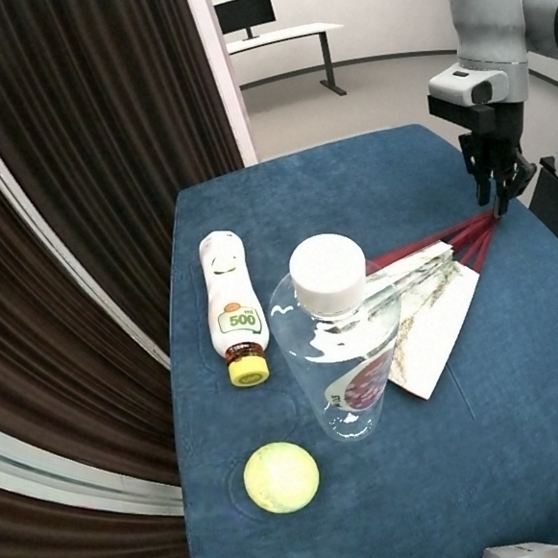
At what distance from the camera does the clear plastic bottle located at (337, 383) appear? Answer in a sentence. It's roughly 13.6 centimeters from the lens.
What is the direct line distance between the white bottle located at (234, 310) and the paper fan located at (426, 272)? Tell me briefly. Around 23.6 centimeters, point to point.
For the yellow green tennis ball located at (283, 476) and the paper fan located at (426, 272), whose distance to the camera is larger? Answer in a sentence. The paper fan is the more distant one.
